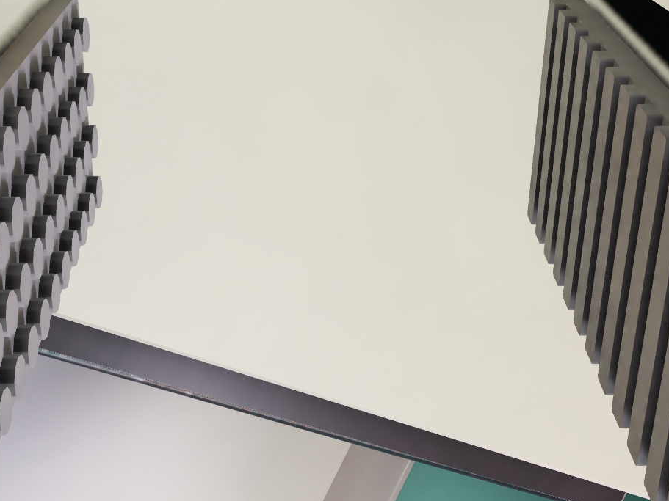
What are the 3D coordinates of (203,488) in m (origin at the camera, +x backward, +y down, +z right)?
(-1.187, 0.259, -0.142)

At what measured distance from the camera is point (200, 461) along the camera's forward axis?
1.173 m

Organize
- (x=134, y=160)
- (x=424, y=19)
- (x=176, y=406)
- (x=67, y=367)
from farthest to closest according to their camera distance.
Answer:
(x=176, y=406) → (x=67, y=367) → (x=424, y=19) → (x=134, y=160)

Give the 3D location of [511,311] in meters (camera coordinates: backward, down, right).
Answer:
(-0.275, 0.015, 0.044)

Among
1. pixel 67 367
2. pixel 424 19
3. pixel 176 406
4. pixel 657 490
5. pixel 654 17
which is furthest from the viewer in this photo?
pixel 176 406

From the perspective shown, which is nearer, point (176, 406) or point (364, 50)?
point (364, 50)

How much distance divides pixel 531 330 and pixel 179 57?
0.122 metres

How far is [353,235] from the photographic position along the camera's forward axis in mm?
243

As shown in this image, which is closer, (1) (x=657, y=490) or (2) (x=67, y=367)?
(1) (x=657, y=490)

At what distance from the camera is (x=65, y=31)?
0.093 metres

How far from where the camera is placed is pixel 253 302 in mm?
236

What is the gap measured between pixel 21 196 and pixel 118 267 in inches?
5.59

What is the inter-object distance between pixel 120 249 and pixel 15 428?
2.930 ft

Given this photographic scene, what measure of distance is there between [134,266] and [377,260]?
0.058 meters

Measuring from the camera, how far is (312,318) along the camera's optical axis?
0.803 ft

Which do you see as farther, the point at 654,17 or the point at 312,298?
the point at 312,298

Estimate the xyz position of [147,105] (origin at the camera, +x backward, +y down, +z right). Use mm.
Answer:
(-208, -28, -36)

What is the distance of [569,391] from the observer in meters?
0.296

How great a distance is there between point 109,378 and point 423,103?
89.2cm

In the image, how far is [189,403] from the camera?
114.1 centimetres

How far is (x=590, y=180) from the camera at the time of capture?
0.086 metres

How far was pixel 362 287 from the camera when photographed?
249 millimetres

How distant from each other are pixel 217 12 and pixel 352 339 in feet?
0.276
